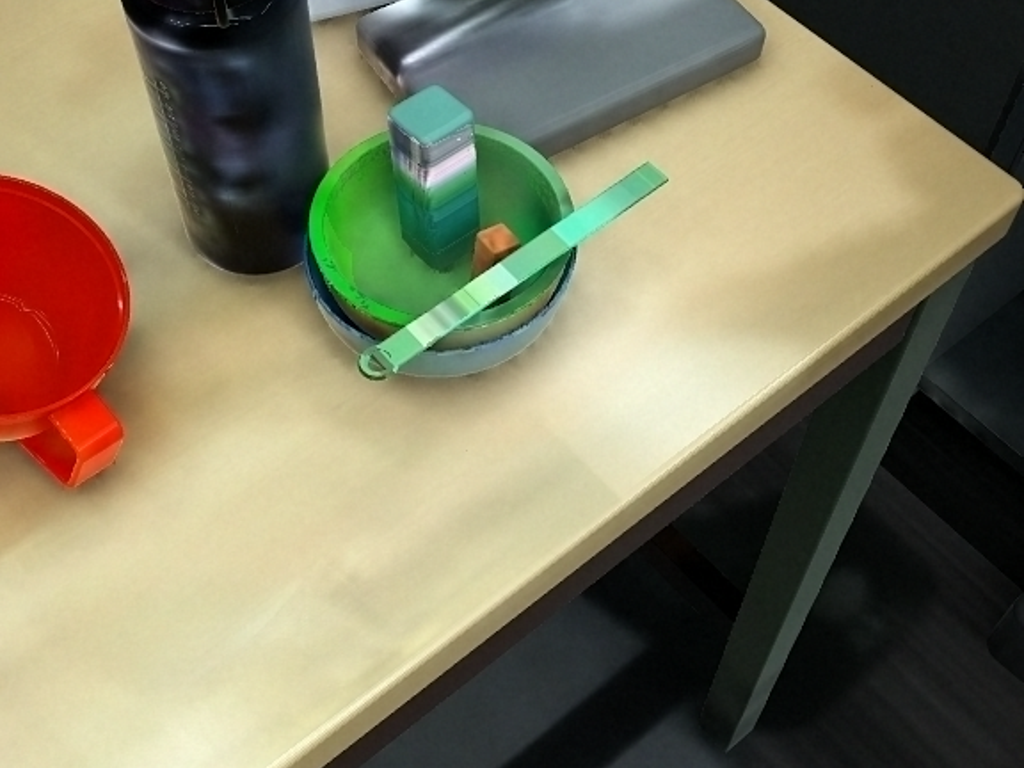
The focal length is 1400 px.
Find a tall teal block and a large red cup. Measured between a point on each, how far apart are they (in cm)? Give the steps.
Tall teal block: pixel (427, 116), depth ≈ 73.0 cm
Large red cup: pixel (0, 365), depth ≈ 76.6 cm
Offset in the image plane ≈ 26.7 cm
Depth offset = 76.6 - 73.0 = 3.6 cm
Straight-line distance = √(offset in the image plane² + depth offset²) = √(26.7² + 3.6²) = 26.9 cm
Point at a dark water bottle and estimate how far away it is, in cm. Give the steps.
Position in the image: (249, 86)
Edges: (156, 126), (321, 100)
Size in pixels = √((321 - 156)² + (126 - 100)²) = 167 px
Actual size ≈ 8.7 cm
Depth = focal length × actual size / size in pixels = 1400 × 8.7 / 167 = 72.9 cm
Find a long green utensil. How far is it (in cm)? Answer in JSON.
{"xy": [525, 255], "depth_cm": 73.2}
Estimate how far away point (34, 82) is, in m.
0.901
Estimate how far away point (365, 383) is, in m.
0.772
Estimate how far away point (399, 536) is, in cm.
72.1
